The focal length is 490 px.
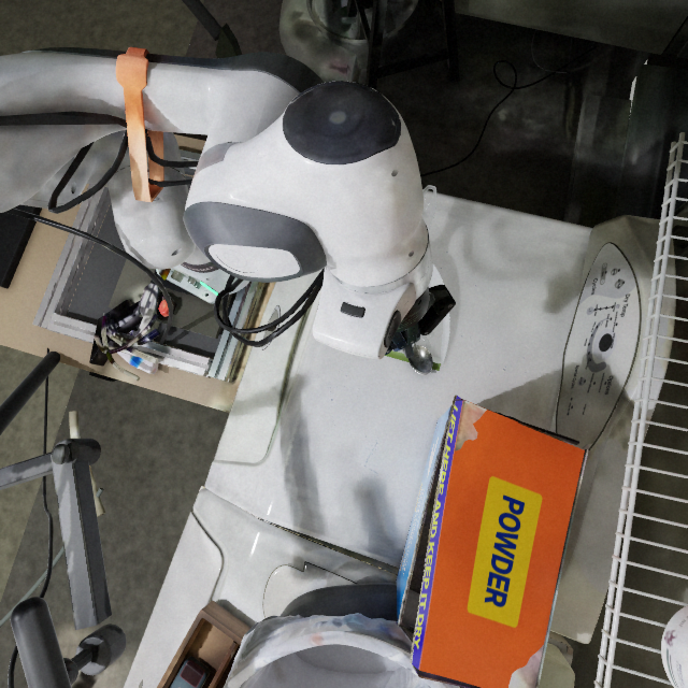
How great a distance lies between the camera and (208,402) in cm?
104.9

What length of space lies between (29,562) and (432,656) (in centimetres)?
191.2

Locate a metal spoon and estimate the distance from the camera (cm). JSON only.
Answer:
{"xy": [425, 359], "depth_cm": 87.7}

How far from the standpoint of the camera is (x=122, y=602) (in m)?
1.777

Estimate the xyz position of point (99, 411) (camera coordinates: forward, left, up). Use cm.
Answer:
(193.0, 96.3, -26.4)

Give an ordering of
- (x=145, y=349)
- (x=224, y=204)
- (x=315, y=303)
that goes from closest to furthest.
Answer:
(x=224, y=204) → (x=315, y=303) → (x=145, y=349)

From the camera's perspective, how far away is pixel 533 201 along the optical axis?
190.7 centimetres

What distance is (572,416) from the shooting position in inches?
30.94

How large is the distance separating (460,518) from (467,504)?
1.6 centimetres

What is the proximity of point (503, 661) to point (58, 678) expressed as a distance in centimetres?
43.3

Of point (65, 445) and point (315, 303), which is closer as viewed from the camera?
point (65, 445)

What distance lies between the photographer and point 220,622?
78.7 cm

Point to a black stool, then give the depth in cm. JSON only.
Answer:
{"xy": [445, 17], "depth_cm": 172.4}

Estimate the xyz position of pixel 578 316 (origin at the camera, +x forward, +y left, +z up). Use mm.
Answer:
(838, -401, 47)

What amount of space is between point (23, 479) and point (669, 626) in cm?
73.2

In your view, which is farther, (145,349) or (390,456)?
(145,349)

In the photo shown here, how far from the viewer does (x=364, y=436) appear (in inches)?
34.25

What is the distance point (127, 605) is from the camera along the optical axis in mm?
1773

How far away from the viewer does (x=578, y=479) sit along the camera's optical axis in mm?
566
